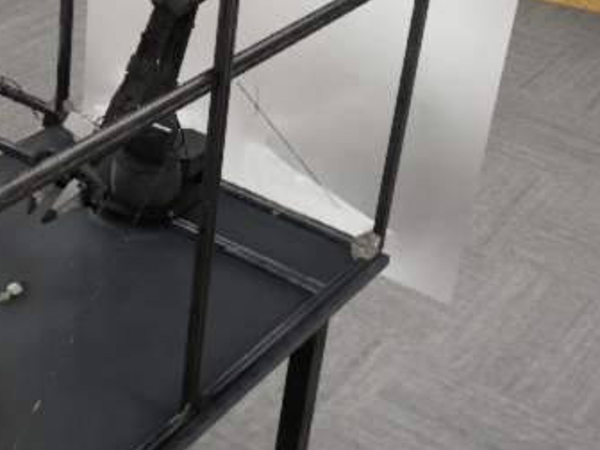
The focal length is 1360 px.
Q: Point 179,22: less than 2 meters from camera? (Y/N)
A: N
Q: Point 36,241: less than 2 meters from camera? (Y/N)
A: N
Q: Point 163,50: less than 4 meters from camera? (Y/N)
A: Y
